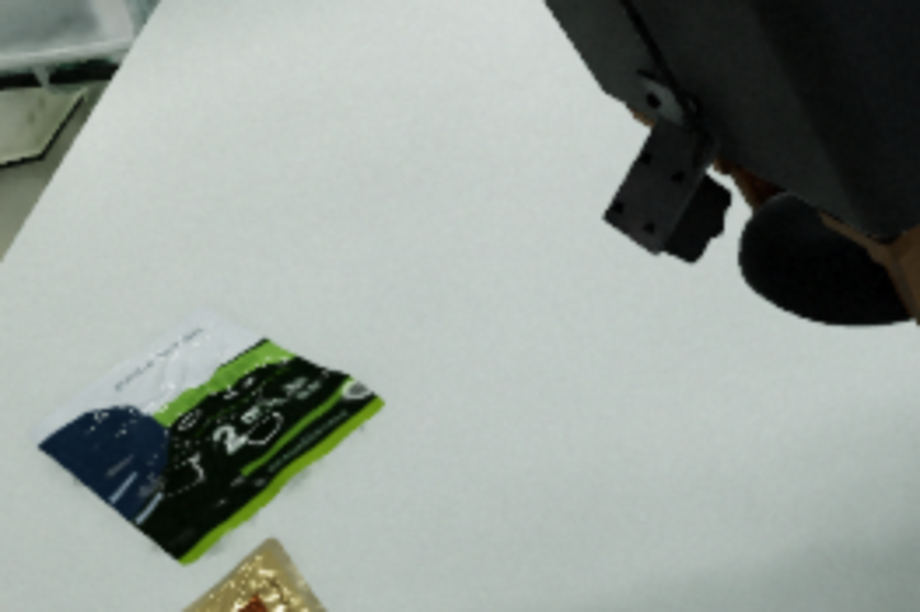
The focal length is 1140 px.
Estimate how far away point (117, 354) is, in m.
0.641
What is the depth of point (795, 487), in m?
0.442
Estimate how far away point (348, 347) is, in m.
0.593
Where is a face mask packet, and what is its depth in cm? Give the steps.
Pixel: (173, 470)
Opposite edges: (105, 502), (289, 350)
Size in the image = sqrt((289 - 105)^2 + (502 - 350)^2) = 239 px
Real size: about 11.7 cm
Distance = focal length * real size / size in the image = 1140 * 11.7 / 239 = 55.8 cm
